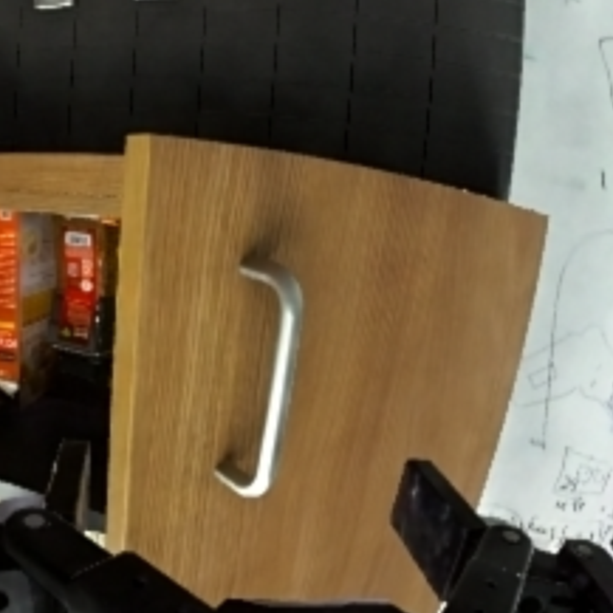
> Estimate how far from the lens the orange food box at pixel <7, 283> is. (Unit: centimetres) Digits only.
66.9
> Give me the depth of point <526, 453>. (Unit: centimetres) Digits only.
92.4
> Point <507, 436> — depth, in centimetres? Digits only.
92.6
> How far does point <218, 481> lie from the point of view of this shot, in centimetres? Digits only.
28.4
